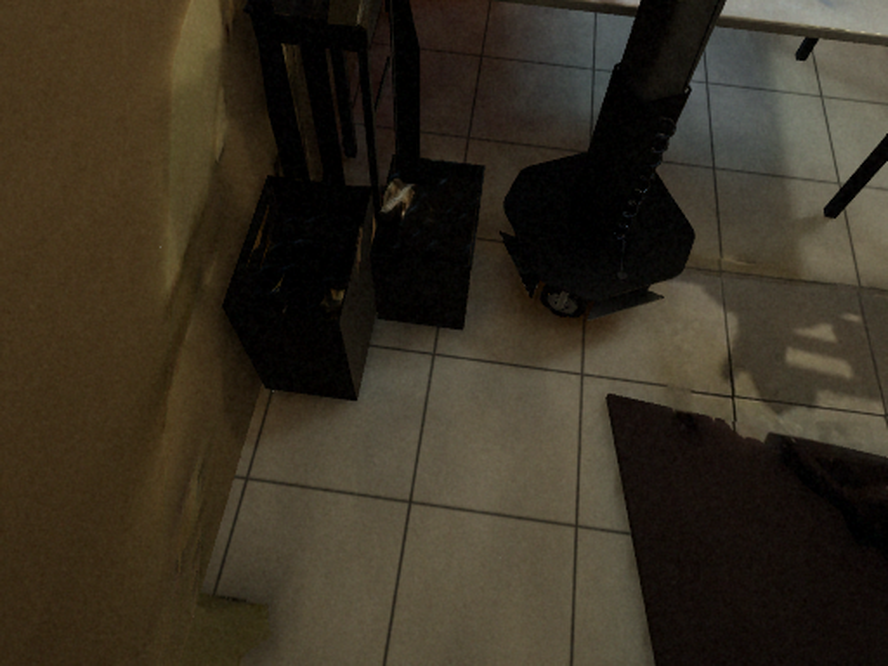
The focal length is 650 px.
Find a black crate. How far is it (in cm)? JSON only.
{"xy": [278, 356], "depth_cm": 174.0}
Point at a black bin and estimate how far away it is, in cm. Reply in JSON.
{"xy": [408, 278], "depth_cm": 185.2}
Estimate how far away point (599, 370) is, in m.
2.028
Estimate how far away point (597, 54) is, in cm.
272.5
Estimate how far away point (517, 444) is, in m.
1.904
